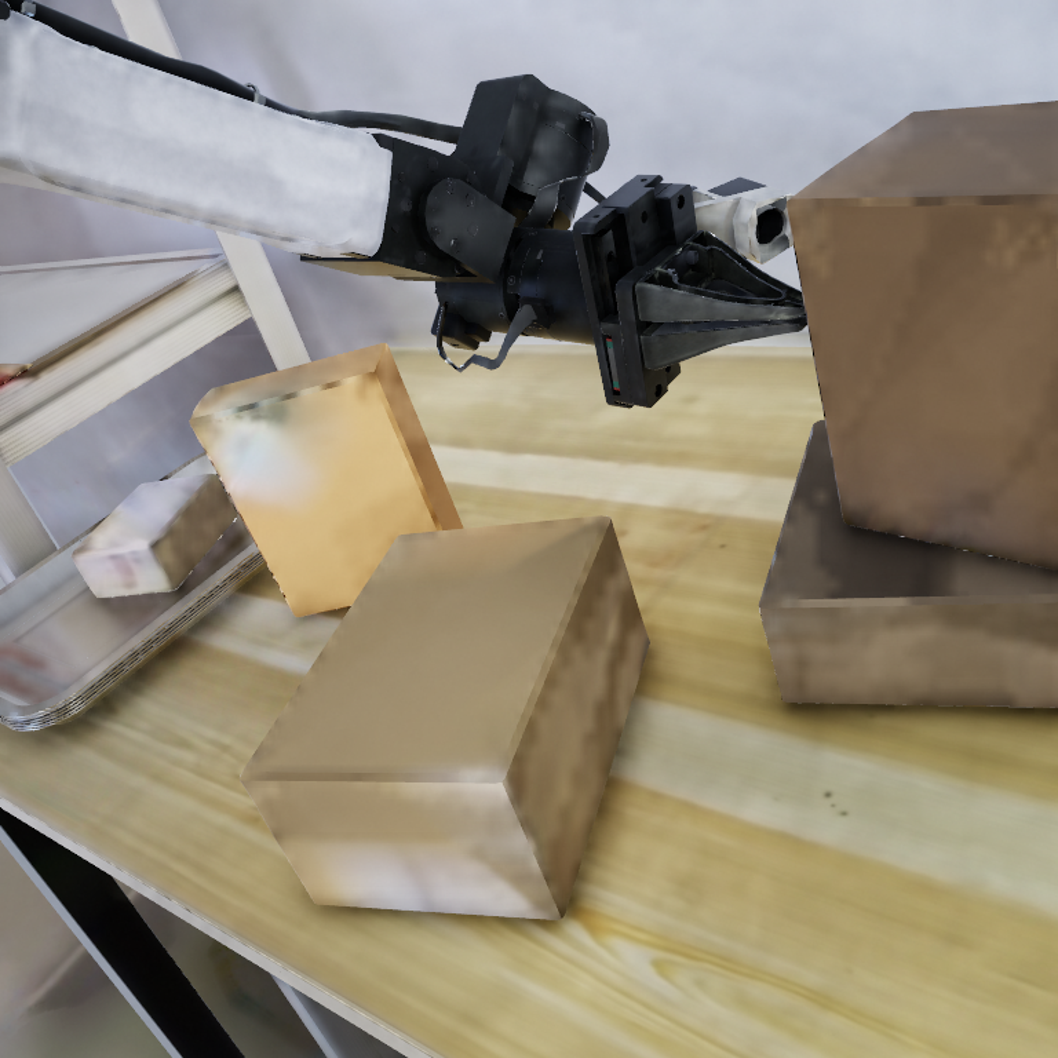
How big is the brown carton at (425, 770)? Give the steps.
Physical size: about 19.4 cm
Opposite edges: (382, 908), (503, 525)
Size in the image = sqrt((503 - 382)^2 + (908 - 525)^2) = 402 px
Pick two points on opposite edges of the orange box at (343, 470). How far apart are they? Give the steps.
Physical size: about 12.6 cm
Opposite edges: (239, 514), (426, 436)
Size in the image = sqrt((426 - 239)^2 + (514 - 436)^2) = 203 px
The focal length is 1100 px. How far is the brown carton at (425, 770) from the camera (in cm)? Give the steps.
Distance = focal length * physical size / size in the image = 1100 * 19.4 / 402 = 53.1 cm
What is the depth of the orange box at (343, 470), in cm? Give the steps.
Distance = focal length * physical size / size in the image = 1100 * 12.6 / 203 = 68.3 cm
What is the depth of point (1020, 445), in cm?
42.8
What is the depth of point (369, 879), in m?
0.48
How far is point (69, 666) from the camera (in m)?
0.74
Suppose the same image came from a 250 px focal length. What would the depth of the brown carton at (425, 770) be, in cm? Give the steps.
Distance = focal length * physical size / size in the image = 250 * 19.4 / 402 = 12.1 cm
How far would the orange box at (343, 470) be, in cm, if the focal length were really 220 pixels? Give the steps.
Distance = focal length * physical size / size in the image = 220 * 12.6 / 203 = 13.7 cm
